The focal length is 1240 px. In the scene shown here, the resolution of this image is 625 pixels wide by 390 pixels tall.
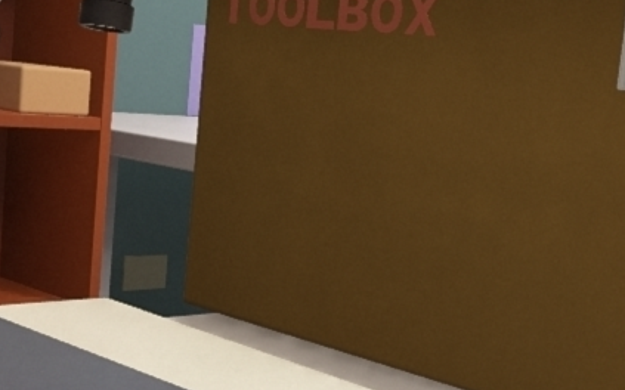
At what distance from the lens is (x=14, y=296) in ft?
7.421

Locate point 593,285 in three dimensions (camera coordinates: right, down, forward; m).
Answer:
(0.131, 0.042, 0.574)

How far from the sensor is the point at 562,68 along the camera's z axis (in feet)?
1.925

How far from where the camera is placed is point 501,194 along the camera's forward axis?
61.1cm

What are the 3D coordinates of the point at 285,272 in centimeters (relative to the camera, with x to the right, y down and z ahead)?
(-1.5, 4.5, 72.0)

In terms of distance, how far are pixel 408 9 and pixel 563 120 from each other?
11.4 cm

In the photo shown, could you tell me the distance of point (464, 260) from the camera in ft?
2.059

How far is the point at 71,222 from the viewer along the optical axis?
2.261m

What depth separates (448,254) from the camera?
635mm

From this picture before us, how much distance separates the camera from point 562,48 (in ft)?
1.925

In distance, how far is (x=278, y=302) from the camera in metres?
0.724

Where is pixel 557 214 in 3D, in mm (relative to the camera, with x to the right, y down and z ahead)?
(117, 10, 588)

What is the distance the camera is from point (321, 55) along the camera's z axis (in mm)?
699

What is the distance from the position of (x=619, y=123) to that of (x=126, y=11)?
30.3 cm

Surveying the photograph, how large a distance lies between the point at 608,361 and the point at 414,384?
11.3 centimetres
